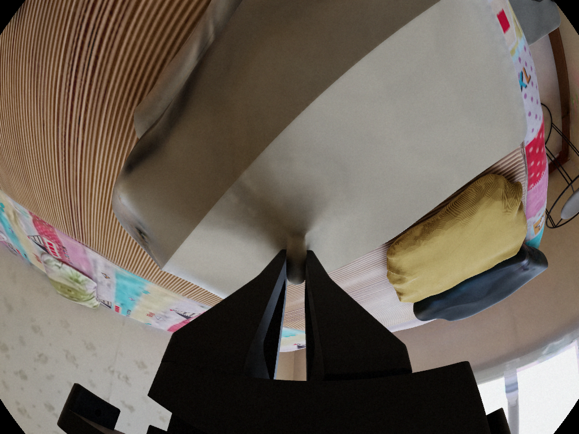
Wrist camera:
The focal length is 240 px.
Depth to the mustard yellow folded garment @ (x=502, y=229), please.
22.3 cm

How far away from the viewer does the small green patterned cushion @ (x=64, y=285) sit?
61.2 cm

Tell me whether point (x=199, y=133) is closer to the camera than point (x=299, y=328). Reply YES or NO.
YES

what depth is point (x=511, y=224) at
21.6 cm

